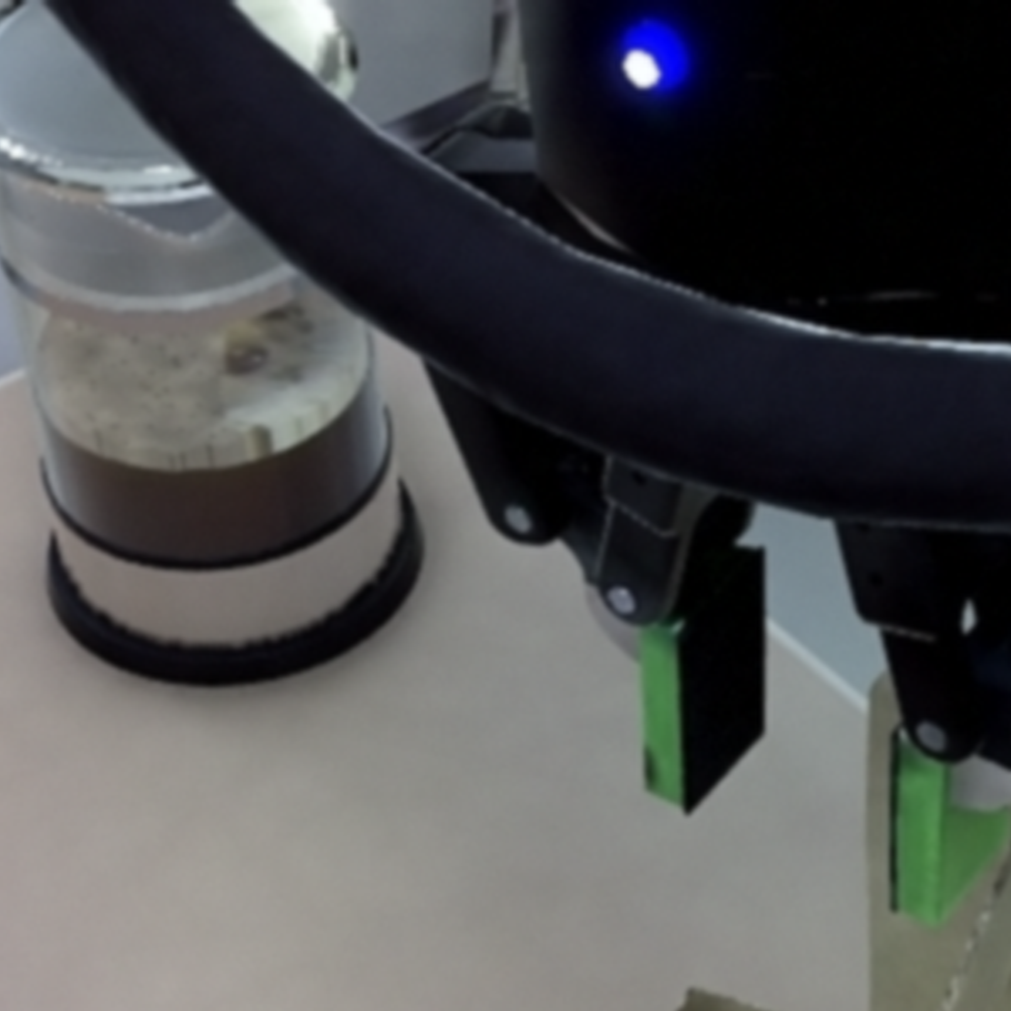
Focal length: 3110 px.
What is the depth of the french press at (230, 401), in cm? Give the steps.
Real size ~ 9.0 cm
Edge pixels: (37, 432), (380, 377)
Size in the image = sqrt((380 - 37)**2 + (432 - 377)**2) = 347 px
Distance from the camera = focal length * real size / size in the image = 3110 * 9.0 / 347 = 80.7 cm
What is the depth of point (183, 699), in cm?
83.5
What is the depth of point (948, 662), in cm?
42.0
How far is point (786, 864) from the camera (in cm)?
79.3
